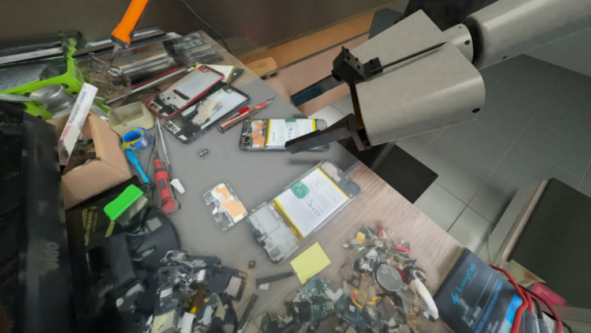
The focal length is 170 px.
### What's the length of the vector from the blue solder wire roll located at 131,140 to the round grey lid located at 382,277?
424 millimetres

### farther from camera: the beige plastic container located at 137,115 or the round grey lid located at 382,277?
the beige plastic container

### Find the depth of the blue solder wire roll located at 131,140.
294 millimetres

### What is the depth value of the spot at pixel 38,73?
264 millimetres

